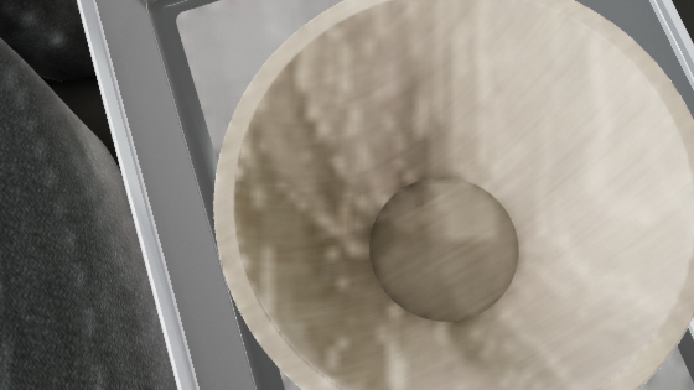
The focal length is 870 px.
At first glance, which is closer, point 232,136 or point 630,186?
point 232,136

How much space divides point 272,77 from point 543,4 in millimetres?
188

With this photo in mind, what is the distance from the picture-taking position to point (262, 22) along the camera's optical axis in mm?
772

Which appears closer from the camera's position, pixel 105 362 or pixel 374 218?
pixel 105 362

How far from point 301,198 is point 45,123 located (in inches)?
7.25

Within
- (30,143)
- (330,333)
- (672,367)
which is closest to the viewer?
(30,143)

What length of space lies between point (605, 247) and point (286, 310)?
9.01 inches

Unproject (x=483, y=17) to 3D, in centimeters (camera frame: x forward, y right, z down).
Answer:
(60.8, 9.5, -12.3)

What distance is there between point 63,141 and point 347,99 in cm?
20.1

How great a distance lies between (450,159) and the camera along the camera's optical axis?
69.6 cm

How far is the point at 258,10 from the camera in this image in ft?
2.544

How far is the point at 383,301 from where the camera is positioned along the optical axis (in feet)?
2.194

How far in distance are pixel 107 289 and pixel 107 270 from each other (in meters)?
0.015

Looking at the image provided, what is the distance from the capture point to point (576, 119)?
627 mm

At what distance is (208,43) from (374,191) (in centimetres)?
20.9

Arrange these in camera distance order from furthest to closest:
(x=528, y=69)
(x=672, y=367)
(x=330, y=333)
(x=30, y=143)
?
(x=672, y=367)
(x=528, y=69)
(x=330, y=333)
(x=30, y=143)

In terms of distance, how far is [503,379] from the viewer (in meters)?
0.581

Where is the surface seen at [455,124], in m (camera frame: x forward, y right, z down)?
(0.679, 0.084, -0.055)

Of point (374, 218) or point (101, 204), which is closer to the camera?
point (101, 204)

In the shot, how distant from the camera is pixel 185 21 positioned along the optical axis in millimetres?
775

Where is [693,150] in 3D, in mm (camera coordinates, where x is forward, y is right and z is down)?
(549, 217, -28)

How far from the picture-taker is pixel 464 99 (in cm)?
66.4

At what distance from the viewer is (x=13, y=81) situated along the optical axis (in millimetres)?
551
